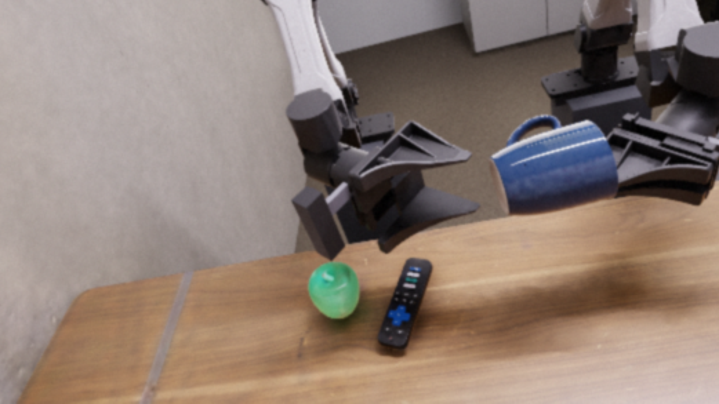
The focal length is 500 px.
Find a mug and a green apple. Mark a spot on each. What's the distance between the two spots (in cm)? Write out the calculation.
Mug: at (569, 177), depth ≈ 47.5 cm
Green apple: at (327, 283), depth ≈ 67.0 cm
Difference across the image ≈ 28.5 cm
Depth difference = 67.0 − 47.5 = 19.5 cm
Total distance = √(difference across the image² + depth difference²) = √(28.5² + 19.5²) = 34.5 cm
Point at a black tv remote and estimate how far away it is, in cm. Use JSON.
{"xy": [403, 313], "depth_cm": 65.6}
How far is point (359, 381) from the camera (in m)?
0.624
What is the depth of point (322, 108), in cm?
56.8
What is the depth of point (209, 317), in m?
0.772
